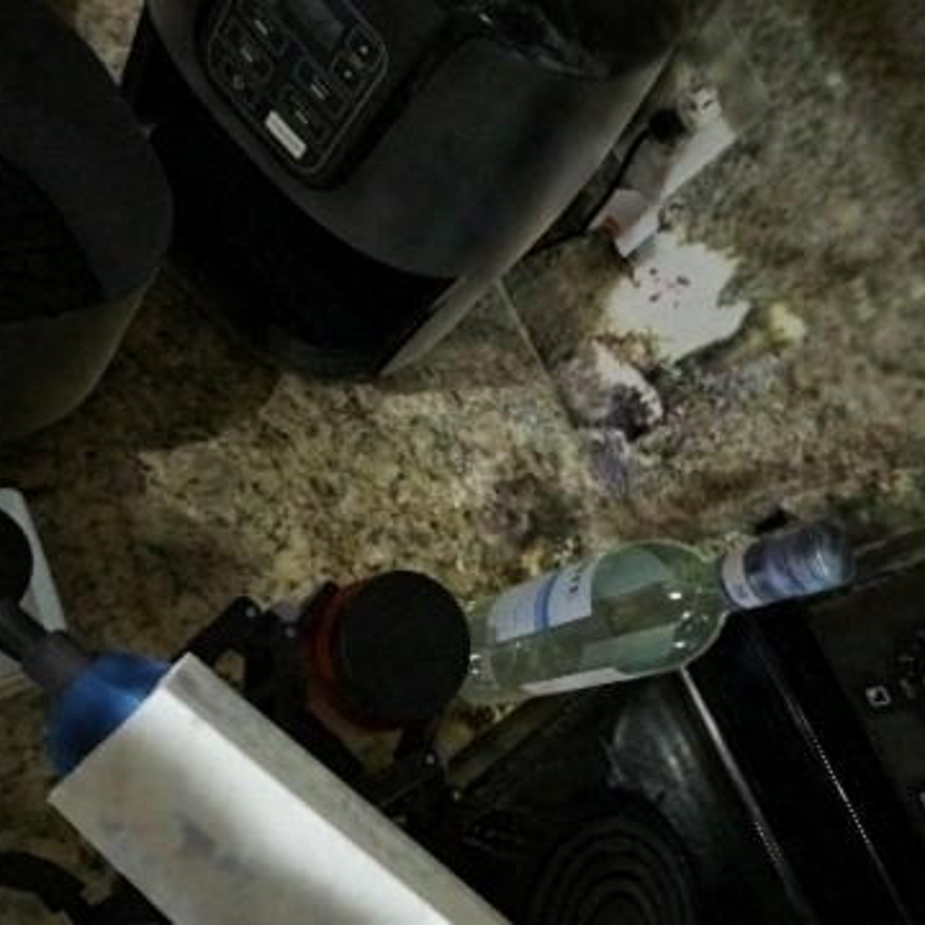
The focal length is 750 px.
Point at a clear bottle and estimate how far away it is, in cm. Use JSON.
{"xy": [641, 628], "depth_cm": 39.6}
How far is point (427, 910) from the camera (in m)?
0.181
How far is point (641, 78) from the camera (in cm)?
39.7
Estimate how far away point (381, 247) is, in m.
0.410
